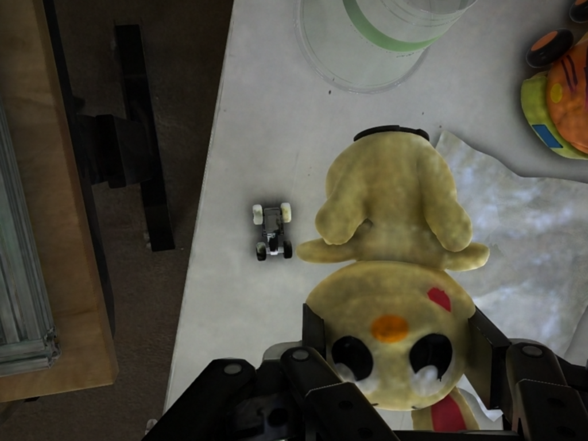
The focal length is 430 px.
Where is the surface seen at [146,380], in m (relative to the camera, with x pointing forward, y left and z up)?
(1.425, 0.490, -0.534)

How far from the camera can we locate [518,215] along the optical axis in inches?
12.45

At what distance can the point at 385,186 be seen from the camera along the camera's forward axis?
147mm

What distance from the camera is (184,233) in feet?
4.46

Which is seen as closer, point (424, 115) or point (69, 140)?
point (424, 115)

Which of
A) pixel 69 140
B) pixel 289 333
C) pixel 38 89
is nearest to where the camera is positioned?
pixel 289 333

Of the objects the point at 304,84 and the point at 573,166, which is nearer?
the point at 304,84

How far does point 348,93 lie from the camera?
28.8cm

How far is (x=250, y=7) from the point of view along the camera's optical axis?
0.27 metres

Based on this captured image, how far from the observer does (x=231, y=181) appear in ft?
0.94

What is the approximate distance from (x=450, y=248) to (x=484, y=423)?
283mm

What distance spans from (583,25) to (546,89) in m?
0.07

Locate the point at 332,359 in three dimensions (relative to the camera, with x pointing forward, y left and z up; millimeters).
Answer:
(143, -13, -47)

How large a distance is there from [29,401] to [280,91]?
545 mm

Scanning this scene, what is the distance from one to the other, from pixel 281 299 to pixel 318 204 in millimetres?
74

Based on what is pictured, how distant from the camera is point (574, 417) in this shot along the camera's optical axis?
3.30 inches

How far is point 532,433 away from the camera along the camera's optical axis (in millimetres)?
81
